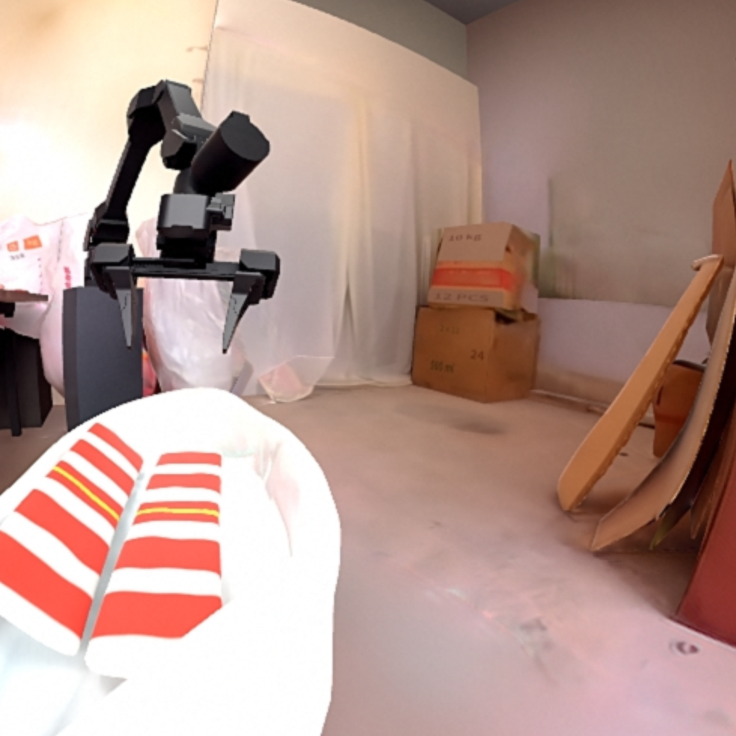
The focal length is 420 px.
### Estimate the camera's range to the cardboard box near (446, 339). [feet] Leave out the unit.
6.8

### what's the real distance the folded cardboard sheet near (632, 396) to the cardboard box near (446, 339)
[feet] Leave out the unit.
4.6

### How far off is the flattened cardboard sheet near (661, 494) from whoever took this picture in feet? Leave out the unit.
1.7

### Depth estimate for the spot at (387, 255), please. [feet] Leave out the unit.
6.9

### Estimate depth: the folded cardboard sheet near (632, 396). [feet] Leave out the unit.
2.3

